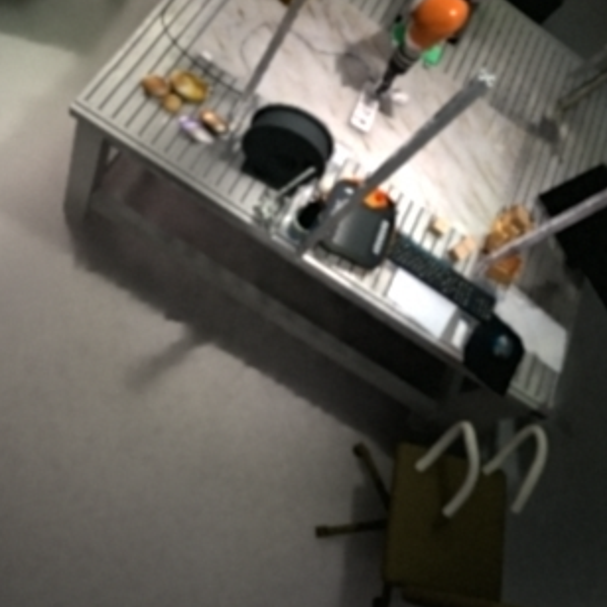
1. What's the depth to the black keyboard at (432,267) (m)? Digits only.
2.13
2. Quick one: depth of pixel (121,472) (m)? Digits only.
2.31
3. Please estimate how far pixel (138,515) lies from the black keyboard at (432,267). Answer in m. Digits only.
1.33
